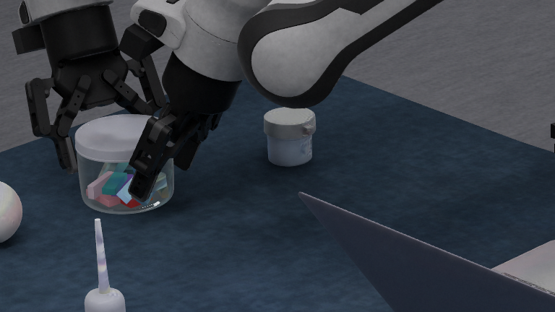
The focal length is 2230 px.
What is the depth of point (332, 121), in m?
2.487
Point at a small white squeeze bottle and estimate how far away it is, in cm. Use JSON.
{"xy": [114, 297], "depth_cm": 190.1}
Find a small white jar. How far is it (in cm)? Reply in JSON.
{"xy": [298, 155], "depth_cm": 237.0}
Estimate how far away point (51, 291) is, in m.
2.121
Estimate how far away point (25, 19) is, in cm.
237.5
